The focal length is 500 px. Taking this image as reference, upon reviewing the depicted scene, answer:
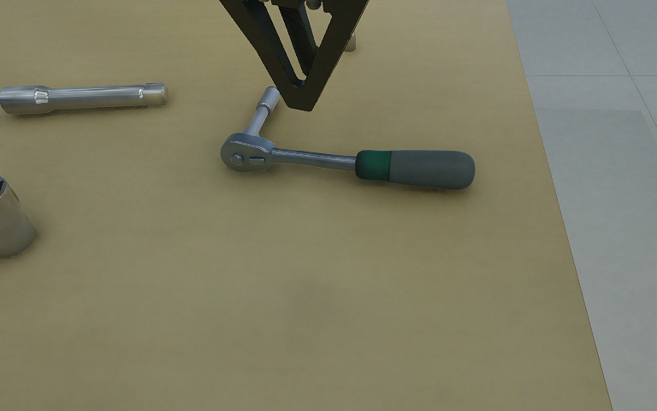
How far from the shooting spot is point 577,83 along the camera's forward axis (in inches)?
64.82

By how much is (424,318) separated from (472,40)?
273 millimetres

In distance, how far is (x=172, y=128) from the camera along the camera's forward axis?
14.29 inches

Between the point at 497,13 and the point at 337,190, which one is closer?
the point at 337,190

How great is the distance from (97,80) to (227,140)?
0.612 feet

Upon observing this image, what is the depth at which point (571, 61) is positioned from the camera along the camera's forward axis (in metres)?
1.74

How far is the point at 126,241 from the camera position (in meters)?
0.29

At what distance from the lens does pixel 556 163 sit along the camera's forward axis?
1.39m

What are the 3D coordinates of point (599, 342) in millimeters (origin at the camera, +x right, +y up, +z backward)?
(542, -275, -1005)

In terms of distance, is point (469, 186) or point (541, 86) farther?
point (541, 86)

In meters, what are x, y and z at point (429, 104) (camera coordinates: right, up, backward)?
(0.072, 0.072, -0.357)

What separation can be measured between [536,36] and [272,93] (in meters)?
1.82

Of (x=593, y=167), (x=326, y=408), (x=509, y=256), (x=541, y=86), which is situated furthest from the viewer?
(x=541, y=86)

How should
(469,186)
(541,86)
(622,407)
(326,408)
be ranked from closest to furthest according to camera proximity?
(326,408), (469,186), (622,407), (541,86)

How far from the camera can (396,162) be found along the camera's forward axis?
0.941ft

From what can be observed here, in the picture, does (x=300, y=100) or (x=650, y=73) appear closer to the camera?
(x=300, y=100)

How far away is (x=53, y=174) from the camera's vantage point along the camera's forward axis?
1.106ft

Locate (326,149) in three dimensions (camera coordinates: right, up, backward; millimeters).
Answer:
(-1, 37, -332)

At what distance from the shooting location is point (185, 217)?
0.977 ft

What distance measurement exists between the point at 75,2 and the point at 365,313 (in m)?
0.50

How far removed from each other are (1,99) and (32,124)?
1.10 inches

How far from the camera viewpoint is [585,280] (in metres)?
1.11

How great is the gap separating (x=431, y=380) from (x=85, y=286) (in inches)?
7.22
